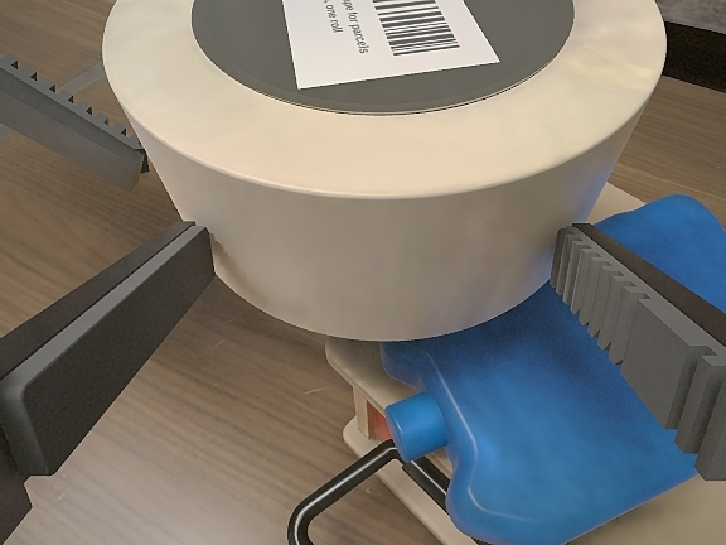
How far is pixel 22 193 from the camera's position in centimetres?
37.9

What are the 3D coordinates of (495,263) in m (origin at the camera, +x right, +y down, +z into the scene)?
(0.025, -0.002, 0.090)

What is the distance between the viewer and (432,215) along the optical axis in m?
0.074

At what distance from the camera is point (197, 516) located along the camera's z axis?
24.4 cm

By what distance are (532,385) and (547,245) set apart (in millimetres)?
56

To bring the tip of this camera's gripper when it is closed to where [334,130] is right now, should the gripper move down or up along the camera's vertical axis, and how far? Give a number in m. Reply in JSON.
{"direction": "up", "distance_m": 0.019}

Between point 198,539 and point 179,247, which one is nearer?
point 179,247

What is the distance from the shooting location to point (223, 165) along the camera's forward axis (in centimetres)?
7.5

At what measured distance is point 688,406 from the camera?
0.172 feet

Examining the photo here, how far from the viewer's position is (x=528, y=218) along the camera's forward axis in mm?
82

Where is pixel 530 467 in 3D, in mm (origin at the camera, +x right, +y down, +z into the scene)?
(43, 50, 122)

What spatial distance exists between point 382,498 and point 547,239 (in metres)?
0.198

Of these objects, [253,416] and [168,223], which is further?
[168,223]

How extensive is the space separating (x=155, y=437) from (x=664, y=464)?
246 mm

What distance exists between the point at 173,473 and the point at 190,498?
0.017 m

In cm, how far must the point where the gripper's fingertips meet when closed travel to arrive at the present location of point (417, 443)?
6.4

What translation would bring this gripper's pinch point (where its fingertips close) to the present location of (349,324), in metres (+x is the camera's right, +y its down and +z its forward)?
(-0.007, 0.016, 0.006)

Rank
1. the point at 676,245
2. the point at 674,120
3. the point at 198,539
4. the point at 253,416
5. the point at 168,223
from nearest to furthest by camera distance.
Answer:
1. the point at 676,245
2. the point at 198,539
3. the point at 253,416
4. the point at 168,223
5. the point at 674,120

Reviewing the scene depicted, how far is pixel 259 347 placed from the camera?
297 mm

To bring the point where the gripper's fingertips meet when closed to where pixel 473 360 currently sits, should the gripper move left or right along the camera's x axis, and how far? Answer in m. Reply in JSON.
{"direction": "right", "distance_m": 0.028}

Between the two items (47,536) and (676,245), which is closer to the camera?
(676,245)

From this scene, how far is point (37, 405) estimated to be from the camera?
50mm

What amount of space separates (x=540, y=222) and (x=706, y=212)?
0.126 metres

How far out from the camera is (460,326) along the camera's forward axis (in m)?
0.108

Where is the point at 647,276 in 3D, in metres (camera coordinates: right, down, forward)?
(0.043, 0.001, 0.070)

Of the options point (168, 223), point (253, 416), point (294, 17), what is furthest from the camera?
point (168, 223)

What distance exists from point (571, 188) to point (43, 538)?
0.290 metres
